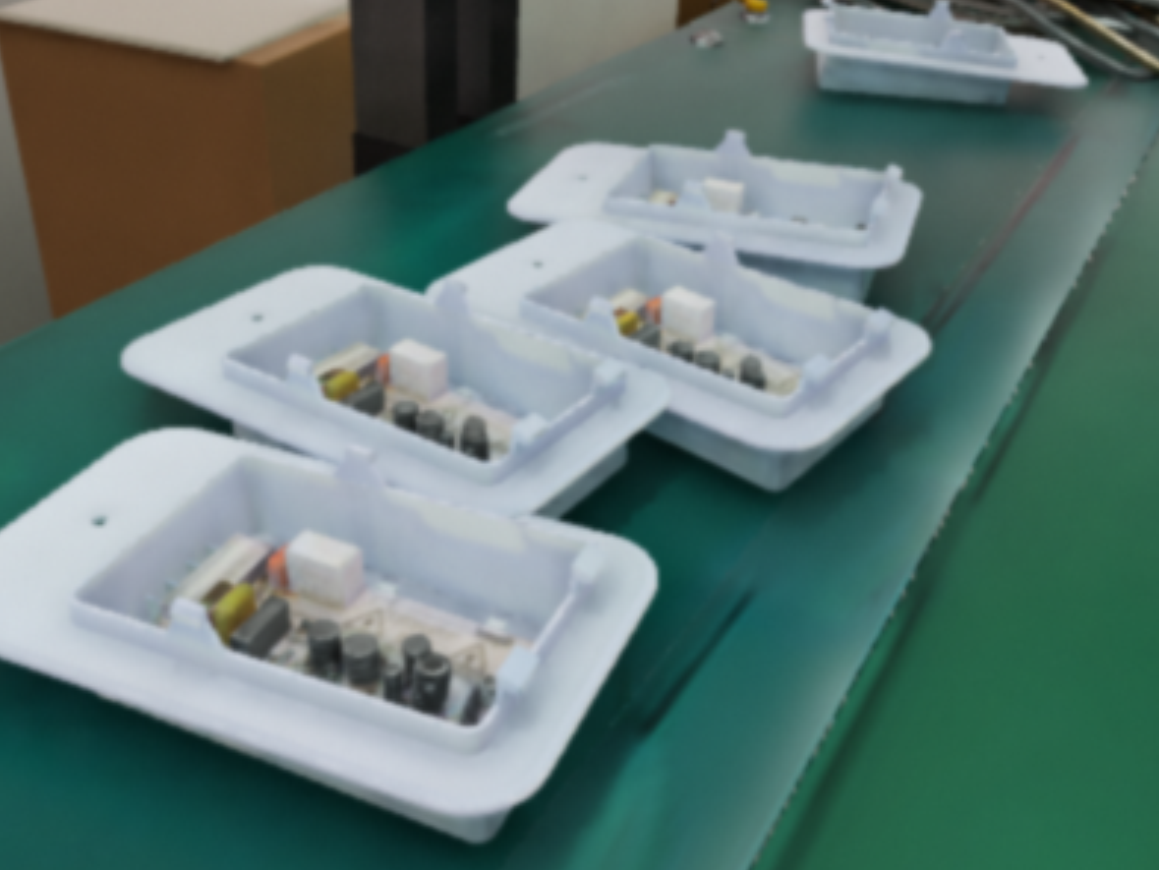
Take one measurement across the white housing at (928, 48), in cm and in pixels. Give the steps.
Actual size ≈ 18.1 cm
Edges: (805, 38), (1076, 62)
Size in the image = √((1076 − 805)² + (62 − 38)²) = 272 px
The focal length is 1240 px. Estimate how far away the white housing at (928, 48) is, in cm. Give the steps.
Distance = focal length × actual size ÷ size in the image = 1240 × 18.1 ÷ 272 = 82.5 cm
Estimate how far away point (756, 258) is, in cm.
53.4
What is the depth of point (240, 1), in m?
1.69
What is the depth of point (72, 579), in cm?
32.6
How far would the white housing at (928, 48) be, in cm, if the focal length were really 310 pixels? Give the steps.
Distance = focal length × actual size ÷ size in the image = 310 × 18.1 ÷ 272 = 20.6 cm
